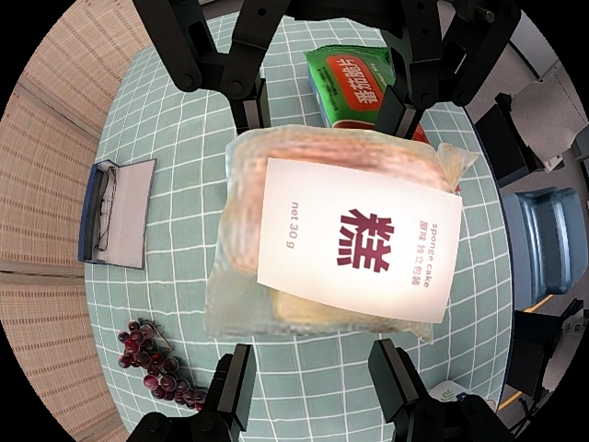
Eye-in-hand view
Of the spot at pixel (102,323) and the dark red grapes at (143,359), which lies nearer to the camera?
dark red grapes at (143,359)

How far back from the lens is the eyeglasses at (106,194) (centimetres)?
24.1

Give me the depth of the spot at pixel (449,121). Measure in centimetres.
24.0

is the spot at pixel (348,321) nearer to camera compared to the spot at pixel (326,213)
no

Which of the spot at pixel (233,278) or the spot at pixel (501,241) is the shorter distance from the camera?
spot at pixel (233,278)

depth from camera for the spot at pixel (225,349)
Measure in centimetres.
20.6

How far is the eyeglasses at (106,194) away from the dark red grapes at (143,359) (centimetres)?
24.5

